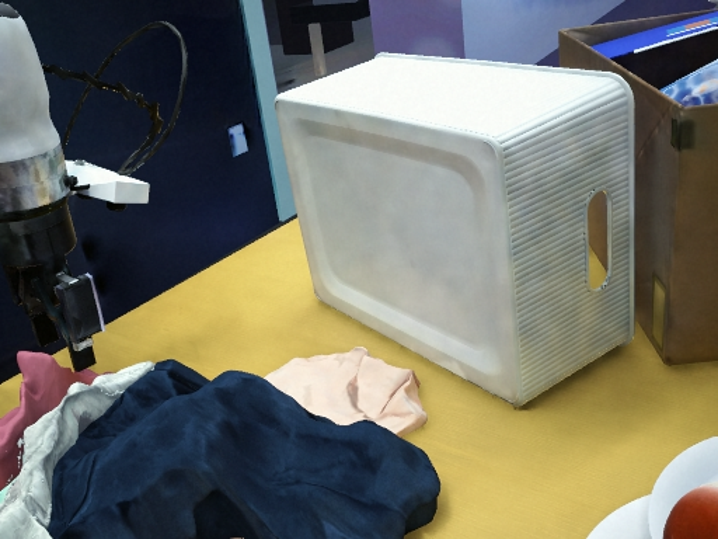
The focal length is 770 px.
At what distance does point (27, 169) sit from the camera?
683 mm

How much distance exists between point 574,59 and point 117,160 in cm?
196.4

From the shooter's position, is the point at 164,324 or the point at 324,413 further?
the point at 164,324

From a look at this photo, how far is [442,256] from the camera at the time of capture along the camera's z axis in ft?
2.49

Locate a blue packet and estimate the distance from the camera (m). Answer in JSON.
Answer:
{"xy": [683, 28], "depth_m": 1.032}

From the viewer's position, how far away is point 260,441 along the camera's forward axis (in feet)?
2.04

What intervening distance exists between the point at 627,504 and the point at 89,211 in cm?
229.3

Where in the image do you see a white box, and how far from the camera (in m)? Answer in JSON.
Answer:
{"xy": [391, 150], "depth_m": 0.753}

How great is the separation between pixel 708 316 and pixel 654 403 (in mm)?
104

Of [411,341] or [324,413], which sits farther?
[411,341]

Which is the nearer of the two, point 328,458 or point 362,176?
point 328,458

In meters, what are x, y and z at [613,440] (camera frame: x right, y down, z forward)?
(0.226, 0.151, 0.686)

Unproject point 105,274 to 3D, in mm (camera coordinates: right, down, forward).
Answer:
(-871, 17, 2661)

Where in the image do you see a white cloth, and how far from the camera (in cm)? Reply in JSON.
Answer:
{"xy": [53, 428], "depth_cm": 59.4}

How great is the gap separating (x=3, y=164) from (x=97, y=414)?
9.15 inches

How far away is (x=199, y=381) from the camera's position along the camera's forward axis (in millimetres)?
713

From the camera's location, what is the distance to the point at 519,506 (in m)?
0.63

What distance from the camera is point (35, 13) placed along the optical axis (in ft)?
7.60

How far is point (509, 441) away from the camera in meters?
0.70

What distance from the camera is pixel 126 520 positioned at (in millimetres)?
542
